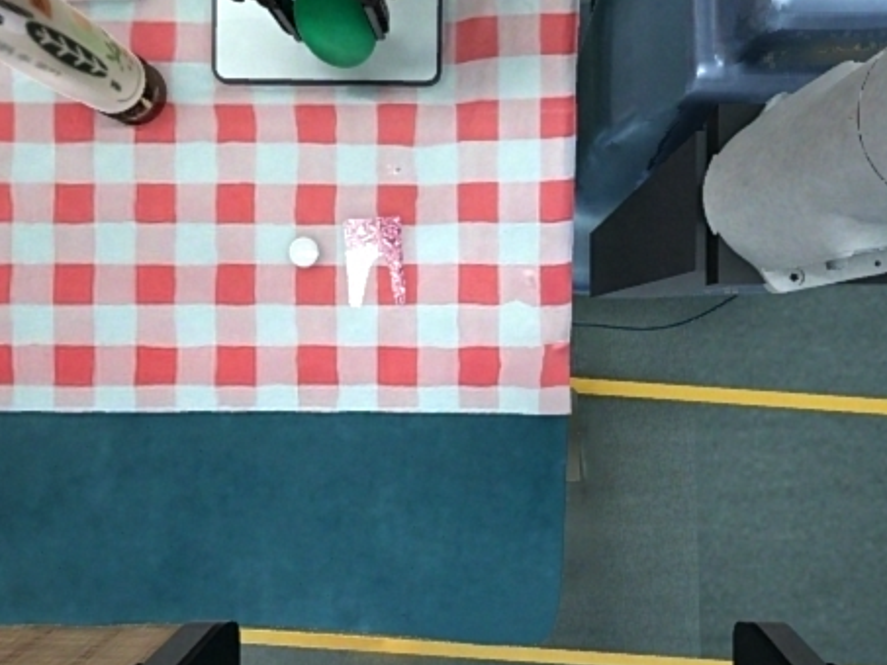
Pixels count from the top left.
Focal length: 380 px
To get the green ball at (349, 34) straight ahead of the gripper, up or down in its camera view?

up

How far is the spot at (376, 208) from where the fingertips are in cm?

37.2

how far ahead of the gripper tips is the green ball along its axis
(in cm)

23.1

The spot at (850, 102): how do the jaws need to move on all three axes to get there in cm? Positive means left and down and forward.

-21.7, -19.3, +16.1

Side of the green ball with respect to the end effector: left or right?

left

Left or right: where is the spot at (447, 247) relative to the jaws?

left

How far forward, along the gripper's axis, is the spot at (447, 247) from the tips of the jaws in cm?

30.4

